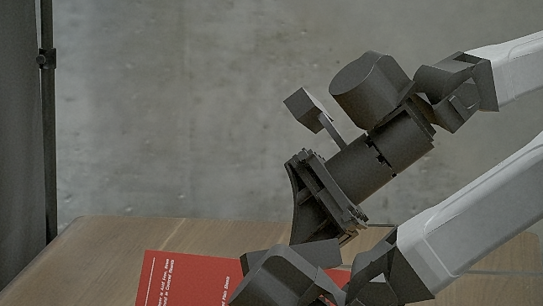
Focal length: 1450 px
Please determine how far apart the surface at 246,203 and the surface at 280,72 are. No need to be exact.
0.2 meters
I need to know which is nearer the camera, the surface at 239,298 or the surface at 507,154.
the surface at 239,298
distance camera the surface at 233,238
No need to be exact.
2.2 meters
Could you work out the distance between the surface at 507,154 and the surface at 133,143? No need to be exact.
0.6 meters
